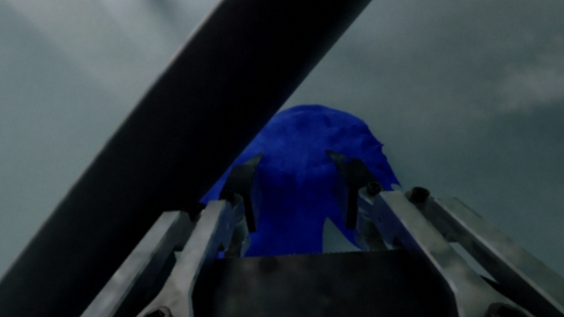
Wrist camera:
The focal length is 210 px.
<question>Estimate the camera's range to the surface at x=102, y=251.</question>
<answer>Roughly 0.061 metres.</answer>
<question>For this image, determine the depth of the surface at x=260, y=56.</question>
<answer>Maybe 0.066 metres.</answer>
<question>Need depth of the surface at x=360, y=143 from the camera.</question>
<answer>It's roughly 0.138 metres from the lens.</answer>
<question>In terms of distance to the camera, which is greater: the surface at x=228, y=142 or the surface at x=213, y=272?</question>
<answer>That's the surface at x=228, y=142.</answer>
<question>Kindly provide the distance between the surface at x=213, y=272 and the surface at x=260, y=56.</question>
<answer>About 0.062 metres apart.</answer>
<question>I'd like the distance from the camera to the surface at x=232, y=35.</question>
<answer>About 0.068 metres from the camera.</answer>
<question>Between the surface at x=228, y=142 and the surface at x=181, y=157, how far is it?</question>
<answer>Around 0.015 metres.</answer>
